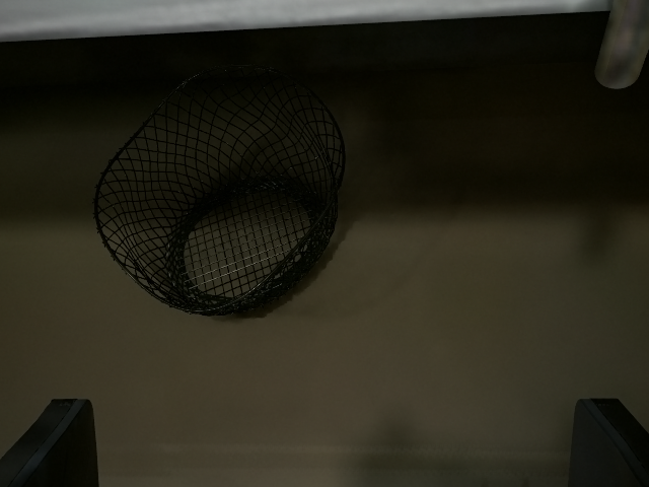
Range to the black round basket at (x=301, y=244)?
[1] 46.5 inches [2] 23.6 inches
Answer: [2] 23.6 inches
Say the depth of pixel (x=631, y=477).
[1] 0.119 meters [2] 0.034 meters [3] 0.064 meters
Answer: [1] 0.119 meters
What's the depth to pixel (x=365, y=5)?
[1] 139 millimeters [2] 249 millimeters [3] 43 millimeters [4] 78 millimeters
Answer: [2] 249 millimeters
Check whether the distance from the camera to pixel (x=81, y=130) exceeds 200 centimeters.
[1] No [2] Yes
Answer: [1] No
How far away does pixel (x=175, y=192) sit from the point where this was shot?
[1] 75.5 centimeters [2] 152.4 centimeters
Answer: [1] 75.5 centimeters
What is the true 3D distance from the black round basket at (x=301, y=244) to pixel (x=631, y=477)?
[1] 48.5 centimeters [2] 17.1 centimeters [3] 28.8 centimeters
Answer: [1] 48.5 centimeters
